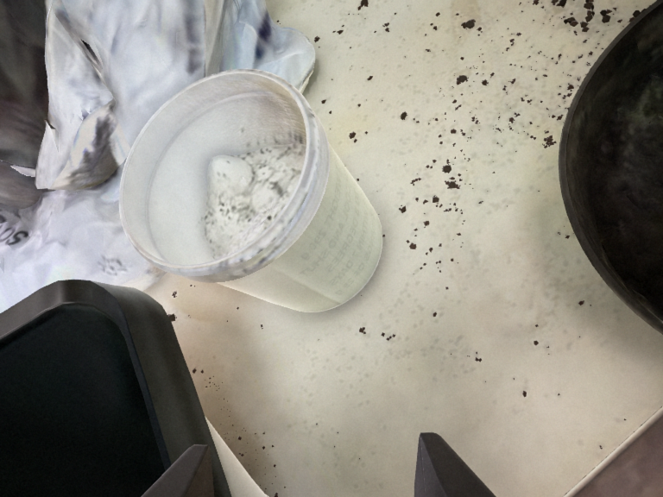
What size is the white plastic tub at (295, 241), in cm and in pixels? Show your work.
Physical span ≈ 12.2 cm
Opposite edges: (131, 147), (378, 219)
Apparent span = sqrt((378 - 131)^2 + (219 - 147)^2) = 257 px
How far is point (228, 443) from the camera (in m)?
0.34
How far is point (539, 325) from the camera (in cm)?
29.8
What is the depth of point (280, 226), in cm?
24.5
